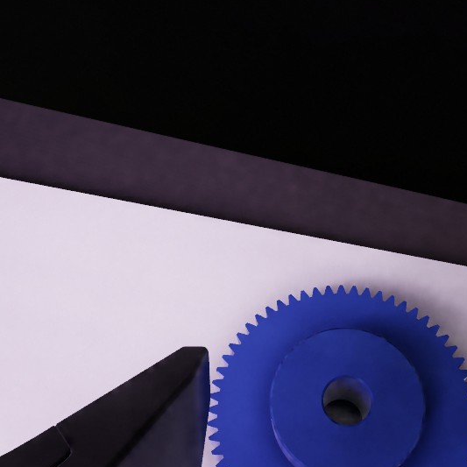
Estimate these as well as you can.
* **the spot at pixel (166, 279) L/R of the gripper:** left
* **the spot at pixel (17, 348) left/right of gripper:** left
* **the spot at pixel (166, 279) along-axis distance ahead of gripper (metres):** 0.067
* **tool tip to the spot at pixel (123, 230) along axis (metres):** 0.077
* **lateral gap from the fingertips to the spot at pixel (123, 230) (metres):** left 0.056
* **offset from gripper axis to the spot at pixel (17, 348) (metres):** left 0.079 / down 0.023
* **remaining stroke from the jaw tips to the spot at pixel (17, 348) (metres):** 0.054
